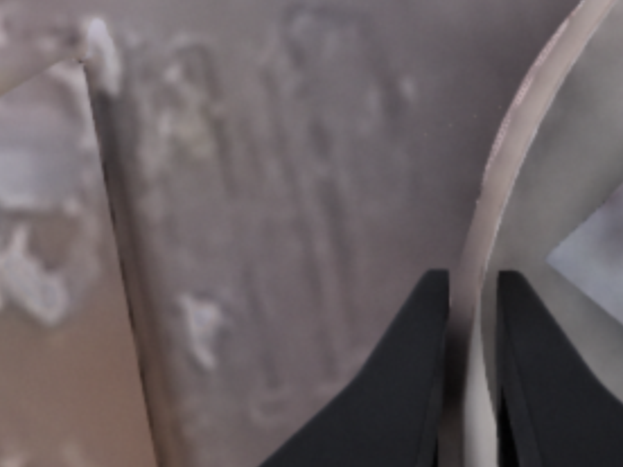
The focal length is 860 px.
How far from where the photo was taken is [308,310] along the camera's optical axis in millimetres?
232

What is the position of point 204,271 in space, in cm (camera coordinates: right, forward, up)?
(-2.7, 23.6, -0.9)

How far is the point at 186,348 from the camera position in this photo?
239mm

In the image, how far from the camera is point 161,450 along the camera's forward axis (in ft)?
0.798

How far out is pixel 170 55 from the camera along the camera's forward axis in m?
0.233

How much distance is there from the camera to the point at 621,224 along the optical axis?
0.146 meters

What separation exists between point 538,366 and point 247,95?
0.160 meters

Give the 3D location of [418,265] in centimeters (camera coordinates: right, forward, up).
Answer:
(2.8, 22.6, -0.8)

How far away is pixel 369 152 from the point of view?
0.739 feet

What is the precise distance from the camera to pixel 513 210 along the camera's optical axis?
0.150m

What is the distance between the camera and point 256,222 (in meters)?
0.233

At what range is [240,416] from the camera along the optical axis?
0.238 meters

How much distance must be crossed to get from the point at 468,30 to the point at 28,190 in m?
0.123

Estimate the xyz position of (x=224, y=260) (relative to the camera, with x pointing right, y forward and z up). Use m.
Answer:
(-0.022, 0.235, -0.007)
